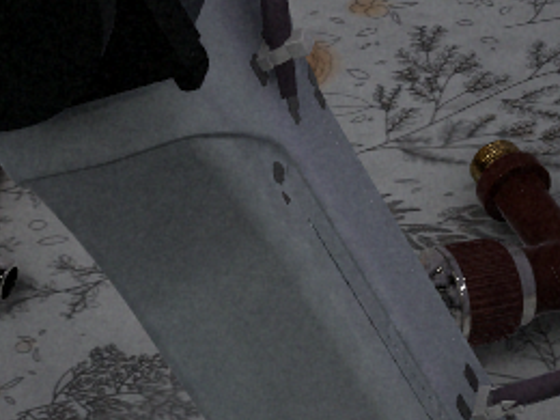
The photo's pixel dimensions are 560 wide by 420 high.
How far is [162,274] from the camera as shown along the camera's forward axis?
1.915 ft

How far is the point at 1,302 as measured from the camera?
979mm

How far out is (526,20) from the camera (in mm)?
1093

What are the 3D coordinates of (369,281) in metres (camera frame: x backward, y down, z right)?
(-0.591, 0.016, 0.020)

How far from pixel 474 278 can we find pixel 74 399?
14.9 centimetres

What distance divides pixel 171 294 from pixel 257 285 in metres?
0.021

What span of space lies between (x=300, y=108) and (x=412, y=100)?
1.578 ft

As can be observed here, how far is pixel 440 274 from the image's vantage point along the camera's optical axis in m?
0.925

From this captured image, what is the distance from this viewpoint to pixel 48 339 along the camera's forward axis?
3.161ft

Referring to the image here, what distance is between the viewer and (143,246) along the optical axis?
22.75 inches

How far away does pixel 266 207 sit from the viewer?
0.566 m

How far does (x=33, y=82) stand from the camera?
1.723 feet

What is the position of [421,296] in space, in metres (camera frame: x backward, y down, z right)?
(-0.613, 0.020, 0.033)
